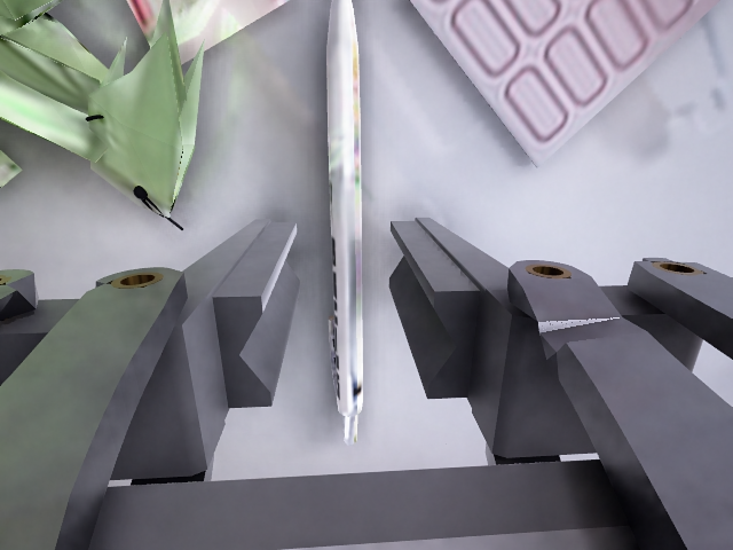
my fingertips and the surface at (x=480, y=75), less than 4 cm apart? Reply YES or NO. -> NO
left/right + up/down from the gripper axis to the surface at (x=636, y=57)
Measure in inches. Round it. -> You'd move 3 in to the right and 2 in up.
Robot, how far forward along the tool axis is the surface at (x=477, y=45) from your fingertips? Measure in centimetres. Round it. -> Approximately 1 cm.
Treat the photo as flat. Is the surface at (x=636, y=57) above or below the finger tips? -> In the photo, the surface at (x=636, y=57) is above the finger tips.
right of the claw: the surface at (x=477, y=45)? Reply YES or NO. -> YES
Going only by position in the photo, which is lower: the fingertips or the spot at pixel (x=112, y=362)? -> In the photo, the spot at pixel (x=112, y=362) appears lower than the fingertips.
